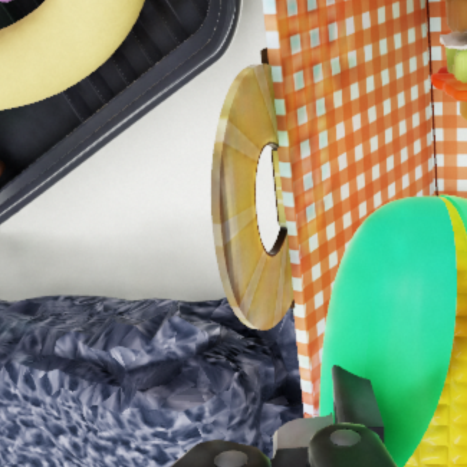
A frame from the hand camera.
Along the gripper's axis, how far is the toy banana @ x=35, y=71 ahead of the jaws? 7.6 inches
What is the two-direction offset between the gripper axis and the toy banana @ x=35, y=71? left: 5.4 inches and up: 2.4 inches
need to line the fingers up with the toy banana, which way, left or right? left
